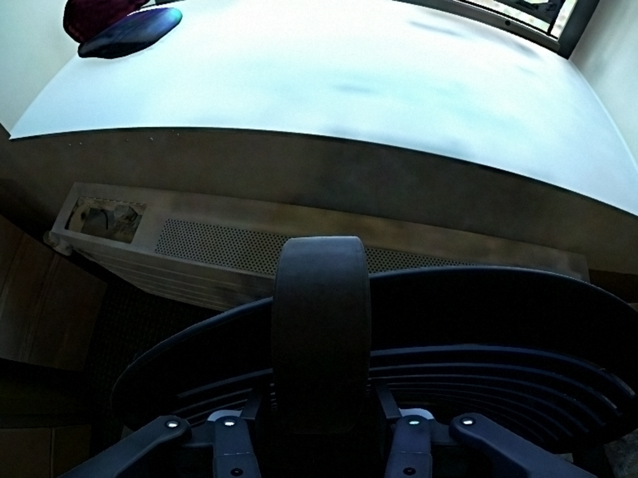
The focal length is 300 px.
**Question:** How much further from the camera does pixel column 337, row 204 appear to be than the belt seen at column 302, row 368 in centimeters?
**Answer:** approximately 32.8cm

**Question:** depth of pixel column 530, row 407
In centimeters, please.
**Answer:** approximately 21.2cm

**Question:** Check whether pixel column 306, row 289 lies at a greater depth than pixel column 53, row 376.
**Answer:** no

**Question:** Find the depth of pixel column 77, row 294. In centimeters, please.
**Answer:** approximately 77.1cm

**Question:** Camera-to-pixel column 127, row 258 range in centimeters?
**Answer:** approximately 46.6cm

